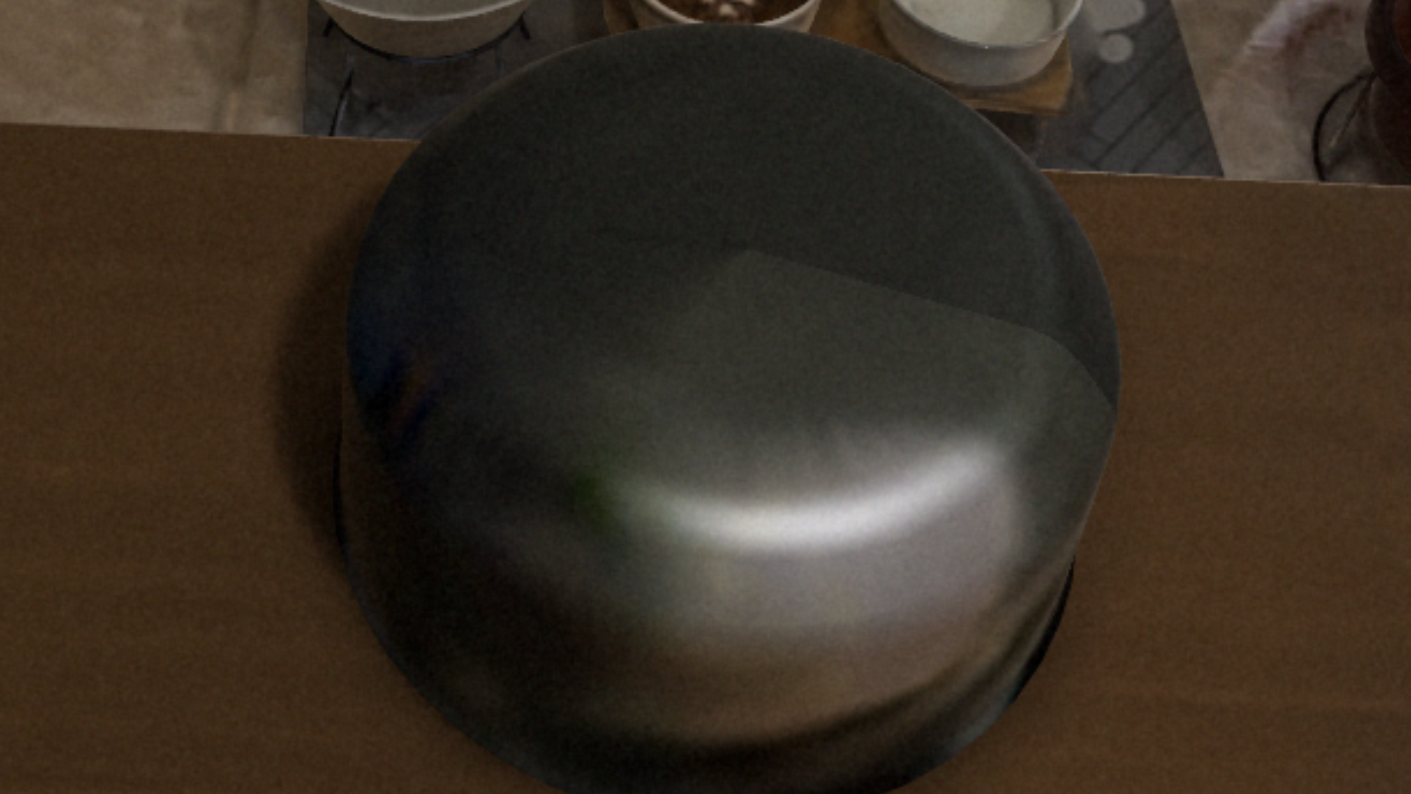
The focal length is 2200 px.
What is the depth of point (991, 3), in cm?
139.9
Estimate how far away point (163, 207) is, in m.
0.39
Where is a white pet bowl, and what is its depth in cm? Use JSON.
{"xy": [1016, 1], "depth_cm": 140.1}
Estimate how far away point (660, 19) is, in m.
1.34
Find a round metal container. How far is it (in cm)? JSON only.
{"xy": [808, 471], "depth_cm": 29.3}
